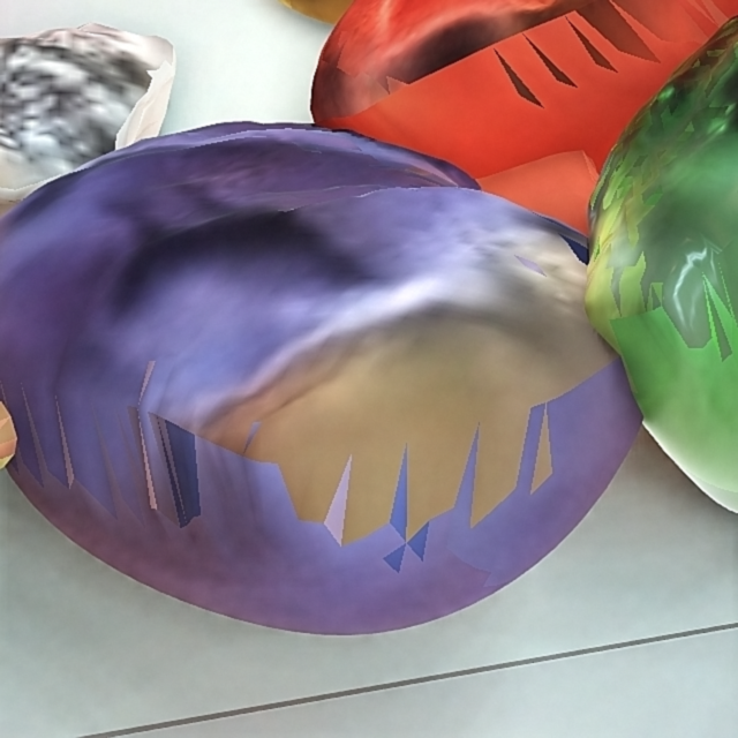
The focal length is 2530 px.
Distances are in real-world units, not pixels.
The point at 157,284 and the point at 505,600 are 10.6 cm apart.
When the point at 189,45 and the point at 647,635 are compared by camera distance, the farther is the point at 189,45.
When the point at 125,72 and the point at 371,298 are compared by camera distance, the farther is the point at 125,72.
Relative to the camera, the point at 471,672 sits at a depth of 52.8 cm.
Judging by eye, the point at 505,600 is 53.7 cm from the camera.
